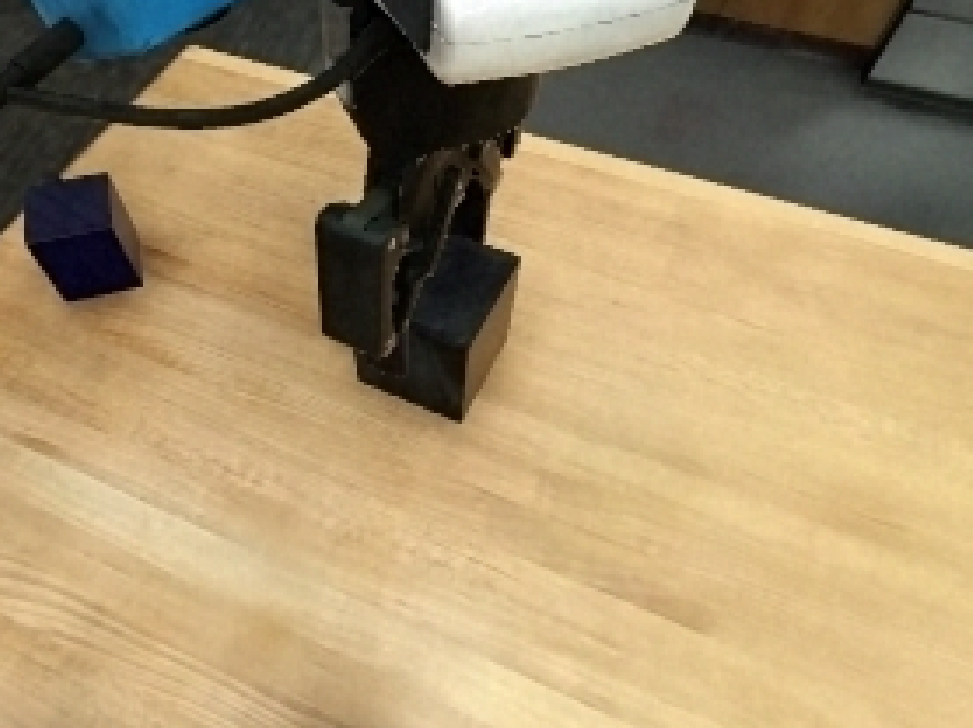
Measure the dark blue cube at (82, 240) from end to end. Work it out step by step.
Actual size ≈ 7.0 cm
Endpoints: (70, 178), (93, 296)
Size in the image = √((93 − 70)² + (296 − 178)²) = 120 px
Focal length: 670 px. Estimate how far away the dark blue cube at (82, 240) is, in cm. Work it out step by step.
Depth = focal length × actual size / size in the image = 670 × 7.0 / 120 = 39.1 cm
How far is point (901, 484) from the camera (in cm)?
34.6
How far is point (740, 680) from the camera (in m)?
0.303
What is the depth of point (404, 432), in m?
0.371
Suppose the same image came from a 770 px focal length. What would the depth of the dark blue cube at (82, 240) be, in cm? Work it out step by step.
Depth = focal length × actual size / size in the image = 770 × 7.0 / 120 = 44.9 cm
